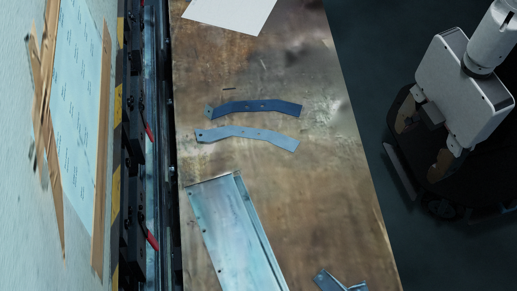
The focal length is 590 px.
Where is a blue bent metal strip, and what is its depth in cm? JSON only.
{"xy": [229, 106], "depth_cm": 135.3}
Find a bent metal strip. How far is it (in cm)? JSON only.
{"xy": [209, 133], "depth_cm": 129.6}
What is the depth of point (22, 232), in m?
0.428
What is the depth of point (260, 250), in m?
1.138
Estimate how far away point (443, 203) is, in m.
1.856
